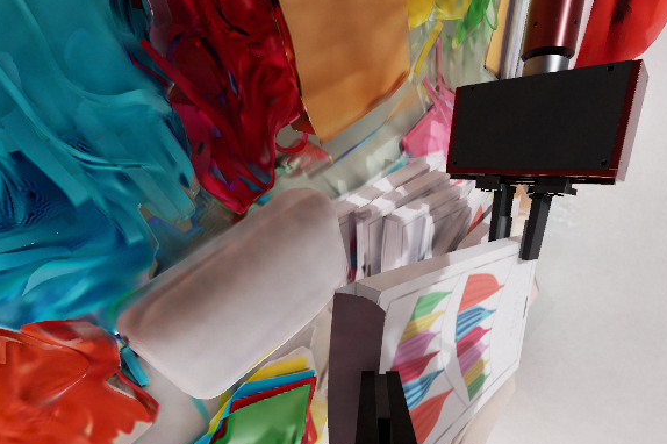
- What's the real length of the white plastic tub, longest dimension?
a: 35.0 cm
b: 5.9 cm
c: 10.7 cm
d: 19.3 cm
- d: 19.3 cm
- The white plastic tub — how wide is it in reality?
a: 6.8 cm
b: 11.6 cm
- b: 11.6 cm
